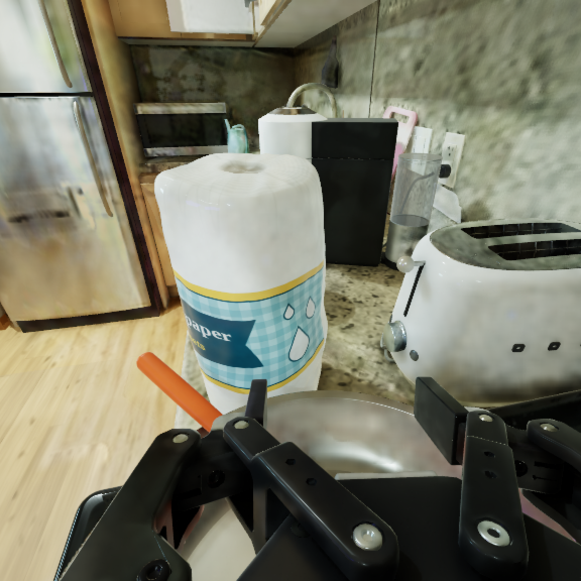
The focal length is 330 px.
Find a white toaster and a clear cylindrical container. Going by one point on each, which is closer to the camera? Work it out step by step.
White toaster: at (505, 337), depth ≈ 34.5 cm
Clear cylindrical container: at (415, 197), depth ≈ 64.6 cm
Depths: 34.5 < 64.6
Closer to the camera: white toaster
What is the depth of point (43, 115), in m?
1.40
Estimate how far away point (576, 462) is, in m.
0.10
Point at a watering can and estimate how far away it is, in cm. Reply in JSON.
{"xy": [239, 139], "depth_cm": 176.4}
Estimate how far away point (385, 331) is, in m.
0.44
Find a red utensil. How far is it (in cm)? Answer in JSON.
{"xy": [166, 379], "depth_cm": 27.4}
